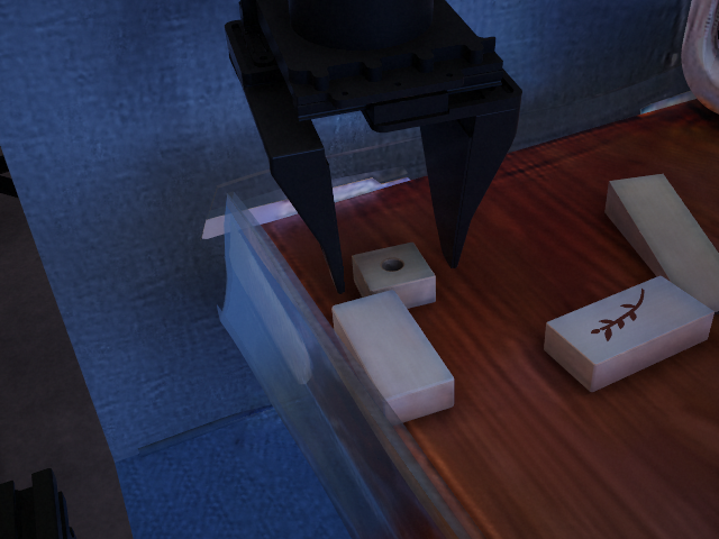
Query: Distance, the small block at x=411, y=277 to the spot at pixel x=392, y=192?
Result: around 10.4 centimeters
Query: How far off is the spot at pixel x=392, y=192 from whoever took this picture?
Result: around 43.1 centimeters
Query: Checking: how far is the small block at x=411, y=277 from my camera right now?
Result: around 33.8 centimeters
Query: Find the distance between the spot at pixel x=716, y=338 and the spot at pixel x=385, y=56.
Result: around 17.6 centimeters
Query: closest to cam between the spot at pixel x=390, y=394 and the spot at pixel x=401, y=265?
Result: the spot at pixel x=390, y=394
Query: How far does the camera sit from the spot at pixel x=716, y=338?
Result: around 31.5 centimeters
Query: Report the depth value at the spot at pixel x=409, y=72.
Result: around 28.5 centimeters
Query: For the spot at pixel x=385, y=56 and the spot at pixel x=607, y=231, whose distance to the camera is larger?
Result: the spot at pixel x=607, y=231
